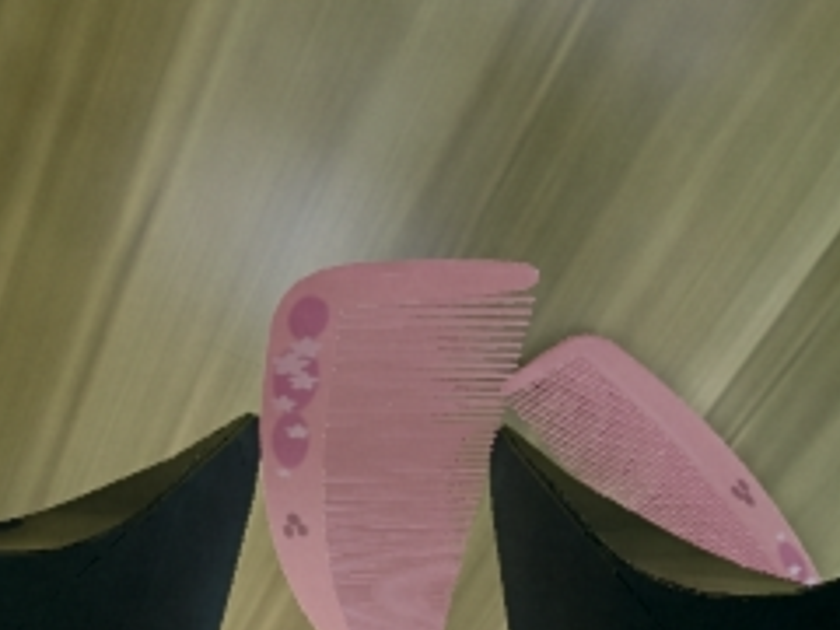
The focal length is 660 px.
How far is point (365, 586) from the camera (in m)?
0.209
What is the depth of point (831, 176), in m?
0.236
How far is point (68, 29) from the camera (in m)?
0.226
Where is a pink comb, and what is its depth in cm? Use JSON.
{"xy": [379, 551], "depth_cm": 19.0}
